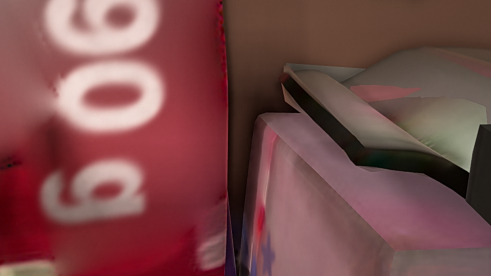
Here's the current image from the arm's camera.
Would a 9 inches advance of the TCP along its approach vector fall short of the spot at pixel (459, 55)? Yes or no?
No.

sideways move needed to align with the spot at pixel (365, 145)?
1.6 inches right.

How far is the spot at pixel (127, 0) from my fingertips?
3.4 inches.

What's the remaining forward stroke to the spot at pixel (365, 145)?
1.5 inches.

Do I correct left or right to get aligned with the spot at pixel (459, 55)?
Right.

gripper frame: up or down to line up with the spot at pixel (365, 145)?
Down.

